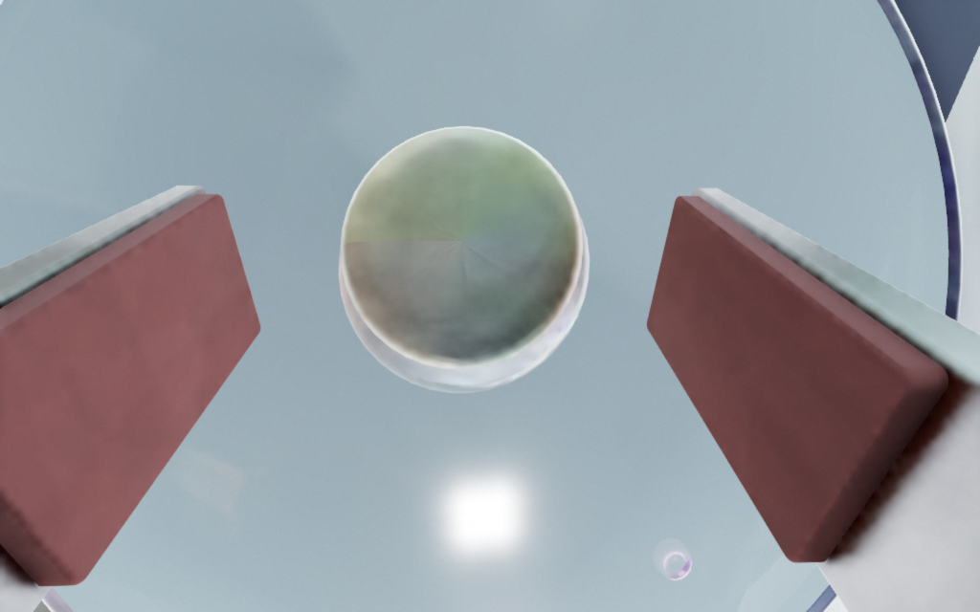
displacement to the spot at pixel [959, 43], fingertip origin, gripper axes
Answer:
176 millimetres right; 29 millimetres up; 114 millimetres forward.
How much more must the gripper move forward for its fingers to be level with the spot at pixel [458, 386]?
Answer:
17 millimetres.
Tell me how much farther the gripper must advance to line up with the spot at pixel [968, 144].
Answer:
103 millimetres.
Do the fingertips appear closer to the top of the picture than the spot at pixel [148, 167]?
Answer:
No.
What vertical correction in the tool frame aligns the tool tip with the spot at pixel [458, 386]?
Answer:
39 millimetres down.
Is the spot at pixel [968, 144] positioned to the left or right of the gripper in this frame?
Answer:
Right.
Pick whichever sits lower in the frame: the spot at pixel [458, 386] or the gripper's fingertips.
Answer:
The spot at pixel [458, 386].
